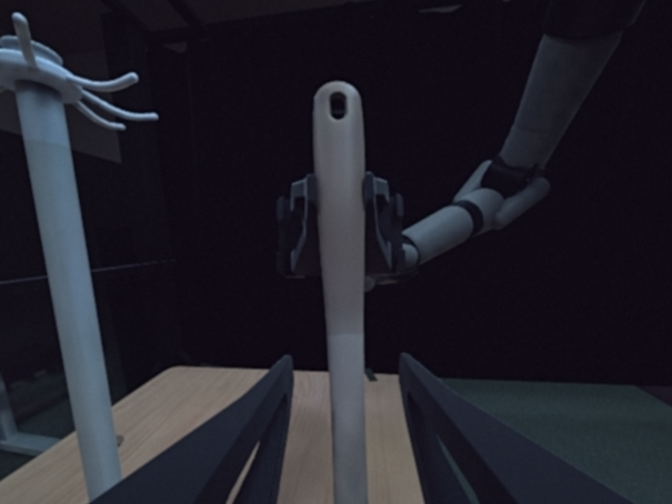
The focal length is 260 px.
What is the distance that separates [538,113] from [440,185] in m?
0.887

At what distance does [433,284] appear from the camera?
1.268 m

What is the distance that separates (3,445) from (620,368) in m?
2.878

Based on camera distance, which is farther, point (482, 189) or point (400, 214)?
point (482, 189)

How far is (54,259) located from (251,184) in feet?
4.411

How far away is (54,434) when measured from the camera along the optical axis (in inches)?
46.60

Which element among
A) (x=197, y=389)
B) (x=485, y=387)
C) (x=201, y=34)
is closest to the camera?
(x=197, y=389)

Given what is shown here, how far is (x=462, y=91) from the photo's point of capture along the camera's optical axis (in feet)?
4.110

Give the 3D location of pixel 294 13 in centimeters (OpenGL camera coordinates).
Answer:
(-18.9, 107.4, -130.7)

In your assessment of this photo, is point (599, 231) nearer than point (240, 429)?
No

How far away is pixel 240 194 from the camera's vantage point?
141.5 centimetres

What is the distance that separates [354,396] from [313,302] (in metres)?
1.293

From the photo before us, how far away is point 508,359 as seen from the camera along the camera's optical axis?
126.0 cm

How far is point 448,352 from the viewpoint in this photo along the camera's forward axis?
4.263 feet

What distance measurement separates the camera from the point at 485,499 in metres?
0.044

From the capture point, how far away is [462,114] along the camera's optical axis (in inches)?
49.41

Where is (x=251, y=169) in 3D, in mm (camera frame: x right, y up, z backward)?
(-445, 419, -1420)

